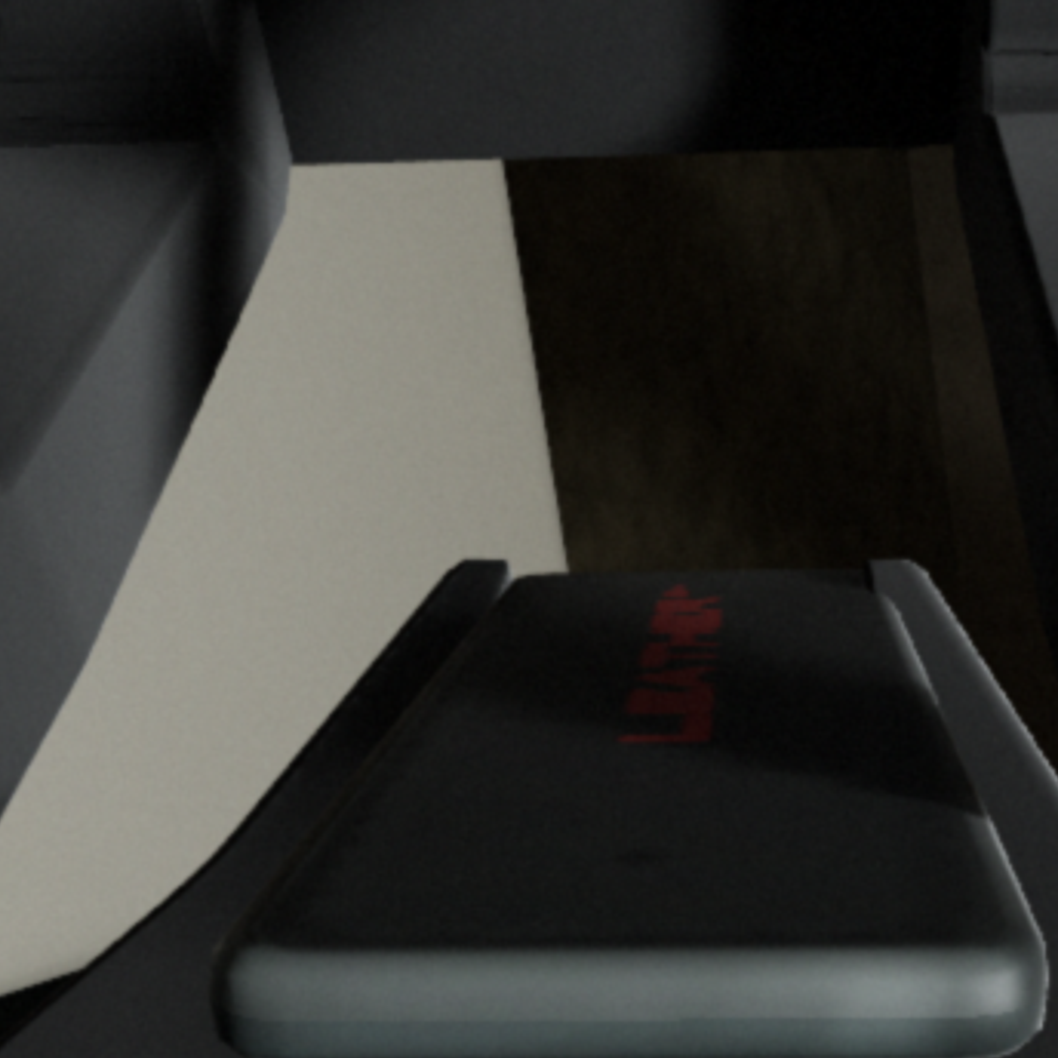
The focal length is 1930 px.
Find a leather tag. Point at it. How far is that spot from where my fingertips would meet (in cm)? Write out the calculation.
Where the fingertips would meet: at (689, 633), depth ≈ 11.3 cm
Leather tag: at (588, 859), depth ≈ 5.5 cm
Ahead = object depth - fingertip depth = 5.5 - 11.3 = -5.8 cm
Right of the fingertips ≈ -0.1 cm
Down from the fingertips ≈ 0.3 cm
Distance = √(ahead² + right² + down²) = √((-5.8)² + (-0.1)² + 0.3²) = 5.8 cm
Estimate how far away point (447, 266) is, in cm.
62.6
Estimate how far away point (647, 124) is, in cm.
12.7
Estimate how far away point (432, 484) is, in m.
0.609
